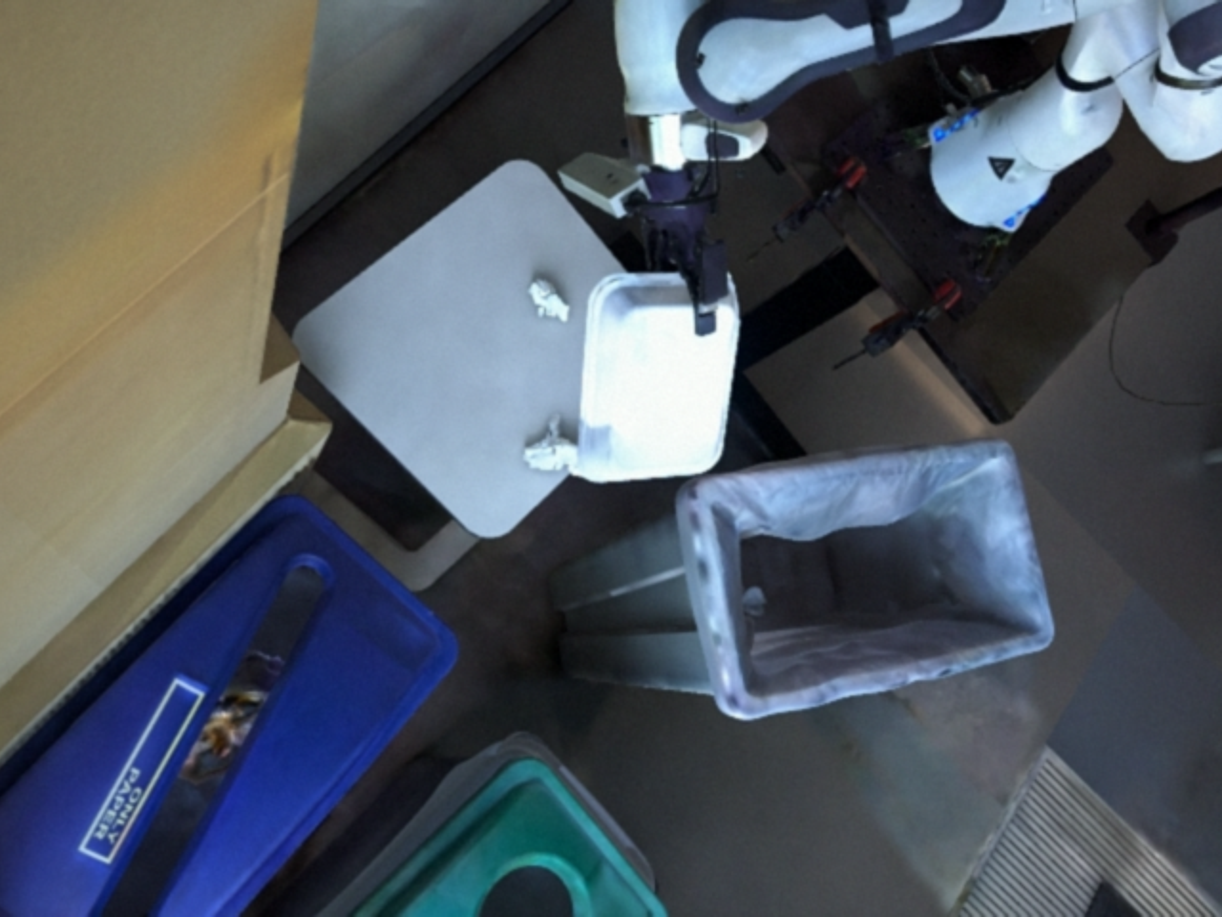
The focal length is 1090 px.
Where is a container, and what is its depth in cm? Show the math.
Pixel: (652, 405)
Edge pixels: (651, 477), (666, 273)
Size in pixels = sqrt((666 - 651)**2 + (477 - 273)**2) = 205 px
Actual size ~ 21.4 cm
Distance = focal length * actual size / size in pixels = 1090 * 21.4 / 205 = 113.8 cm
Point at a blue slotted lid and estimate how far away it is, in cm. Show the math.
Pixel: (125, 715)
Edge pixels: (105, 663), (293, 853)
Size in pixels = sqrt((293 - 105)**2 + (853 - 663)**2) = 267 px
Actual size ~ 28.5 cm
Distance = focal length * actual size / size in pixels = 1090 * 28.5 / 267 = 116.3 cm
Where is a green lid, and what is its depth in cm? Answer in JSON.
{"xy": [526, 789], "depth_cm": 124.1}
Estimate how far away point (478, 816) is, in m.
1.227
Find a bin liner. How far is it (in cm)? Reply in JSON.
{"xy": [928, 560], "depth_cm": 153.9}
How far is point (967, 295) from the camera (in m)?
1.513
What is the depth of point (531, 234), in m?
1.428
